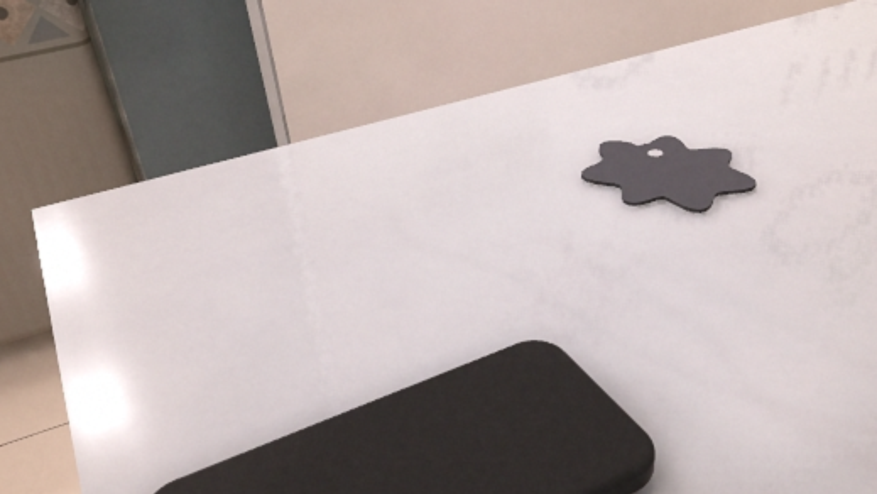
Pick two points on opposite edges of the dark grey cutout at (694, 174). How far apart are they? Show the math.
Actual span: about 8.4 cm
Opposite edges: (593, 164), (755, 181)
Span in pixels = sqrt((755 - 593)^2 + (181 - 164)^2) = 163 px
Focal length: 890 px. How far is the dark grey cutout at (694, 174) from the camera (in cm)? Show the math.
Distance from the camera = focal length * actual span / span in pixels = 890 * 8.4 / 163 = 45.9 cm
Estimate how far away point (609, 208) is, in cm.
44.7
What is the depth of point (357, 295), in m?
0.398
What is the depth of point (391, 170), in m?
0.492
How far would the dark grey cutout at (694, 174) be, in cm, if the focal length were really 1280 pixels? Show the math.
Distance from the camera = focal length * actual span / span in pixels = 1280 * 8.4 / 163 = 66.0 cm
